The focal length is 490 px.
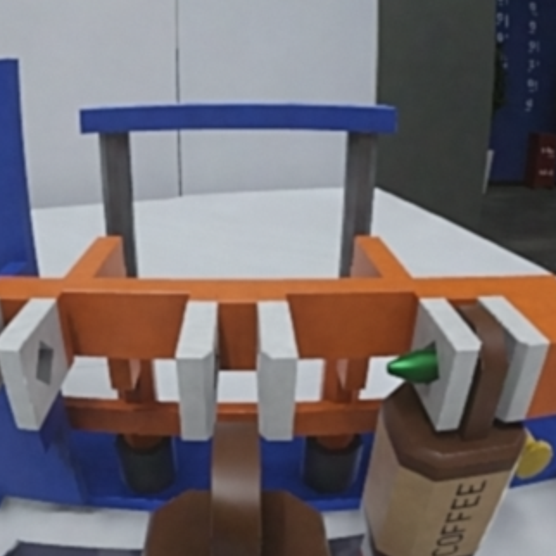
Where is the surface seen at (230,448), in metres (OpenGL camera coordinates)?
(-0.008, -0.028, -0.078)

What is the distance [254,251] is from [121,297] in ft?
1.623

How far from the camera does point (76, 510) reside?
0.770 ft

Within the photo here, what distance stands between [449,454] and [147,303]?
93mm

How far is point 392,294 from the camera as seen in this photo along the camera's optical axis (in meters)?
0.141

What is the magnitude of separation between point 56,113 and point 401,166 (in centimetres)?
74.7

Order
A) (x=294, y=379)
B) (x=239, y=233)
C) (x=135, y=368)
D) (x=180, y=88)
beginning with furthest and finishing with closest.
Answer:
(x=180, y=88)
(x=239, y=233)
(x=135, y=368)
(x=294, y=379)

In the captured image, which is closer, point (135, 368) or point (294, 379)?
point (294, 379)

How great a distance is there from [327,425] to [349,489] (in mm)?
52

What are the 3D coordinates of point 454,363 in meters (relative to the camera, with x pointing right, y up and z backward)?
(0.043, -0.021, -0.111)

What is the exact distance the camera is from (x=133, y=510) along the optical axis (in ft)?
0.782

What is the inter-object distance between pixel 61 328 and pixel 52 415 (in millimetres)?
85

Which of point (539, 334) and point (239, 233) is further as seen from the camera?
point (239, 233)

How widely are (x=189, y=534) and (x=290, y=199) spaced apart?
0.821m

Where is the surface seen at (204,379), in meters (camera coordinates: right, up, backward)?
(-0.016, -0.023, -0.108)

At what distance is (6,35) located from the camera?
71.9 centimetres

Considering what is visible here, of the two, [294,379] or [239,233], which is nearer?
[294,379]

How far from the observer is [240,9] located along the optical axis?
82.7cm

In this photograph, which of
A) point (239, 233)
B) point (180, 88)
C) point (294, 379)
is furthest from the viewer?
point (180, 88)

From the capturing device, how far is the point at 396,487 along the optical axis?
0.127 m

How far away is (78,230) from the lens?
69.4cm

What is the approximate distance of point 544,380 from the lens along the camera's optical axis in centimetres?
11.7

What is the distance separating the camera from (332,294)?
0.139m
